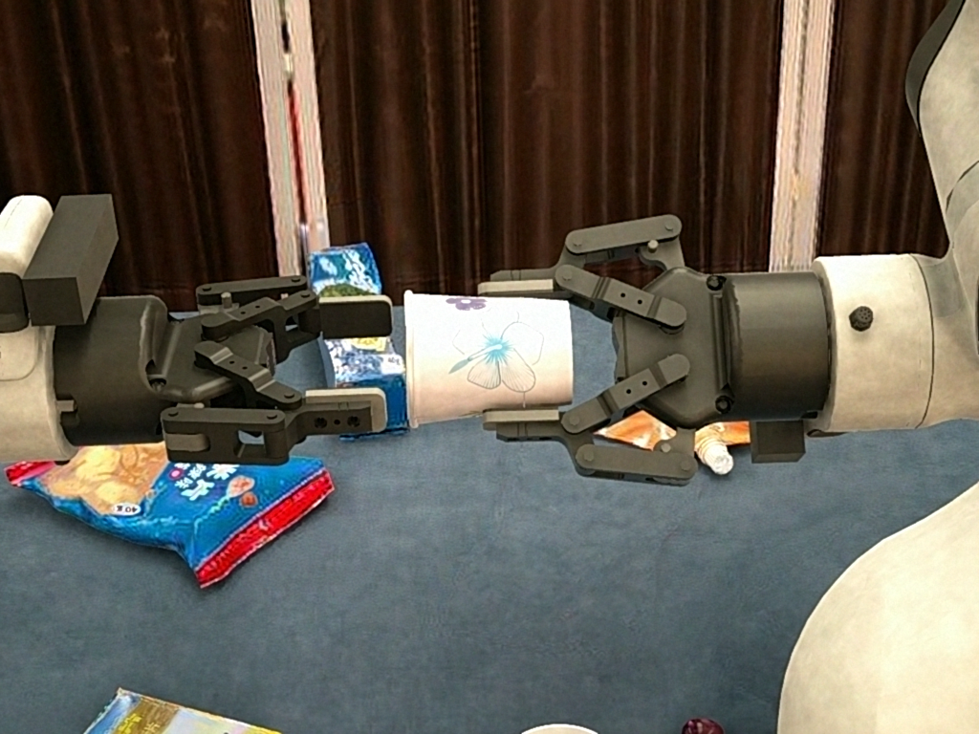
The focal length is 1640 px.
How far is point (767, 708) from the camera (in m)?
0.915
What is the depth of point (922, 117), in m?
0.807
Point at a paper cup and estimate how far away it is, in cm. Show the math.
Location: (446, 349)
Opposite edges: (406, 359), (572, 355)
Size in the image = √((572 - 406)² + (359 - 355)²) = 166 px
Physical size ≈ 8.1 cm
Distance = focal length × physical size / size in the image = 1640 × 8.1 / 166 = 80.0 cm
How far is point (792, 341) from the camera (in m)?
0.794
